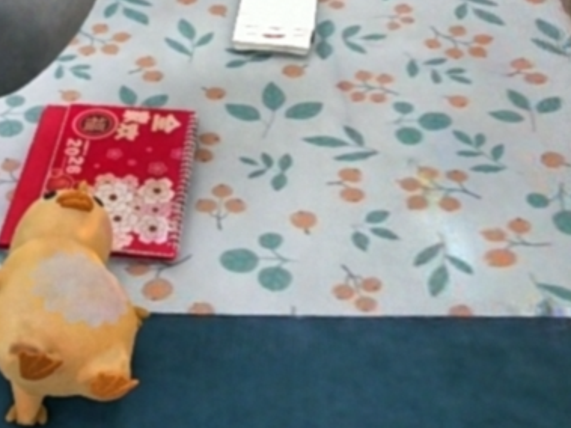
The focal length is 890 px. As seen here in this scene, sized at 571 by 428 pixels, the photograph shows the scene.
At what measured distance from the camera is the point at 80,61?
1.05m

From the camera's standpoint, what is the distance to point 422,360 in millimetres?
775

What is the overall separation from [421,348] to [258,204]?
0.23 meters

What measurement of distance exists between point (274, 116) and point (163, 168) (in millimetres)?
155

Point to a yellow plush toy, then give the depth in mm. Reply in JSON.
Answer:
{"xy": [62, 339], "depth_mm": 661}

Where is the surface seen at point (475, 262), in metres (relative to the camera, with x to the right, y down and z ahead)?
(0.178, 0.047, 0.857)

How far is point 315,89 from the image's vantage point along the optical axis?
1033 mm

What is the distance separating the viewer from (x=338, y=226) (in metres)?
0.88

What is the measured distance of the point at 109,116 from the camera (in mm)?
959

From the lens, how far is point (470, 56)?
1.09m

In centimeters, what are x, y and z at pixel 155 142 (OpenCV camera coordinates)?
(-13.7, -7.5, 93.5)

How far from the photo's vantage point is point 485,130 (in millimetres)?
992

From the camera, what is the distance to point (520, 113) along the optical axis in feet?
3.32

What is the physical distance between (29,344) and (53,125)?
37.0cm

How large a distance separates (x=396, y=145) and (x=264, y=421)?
1.220 ft
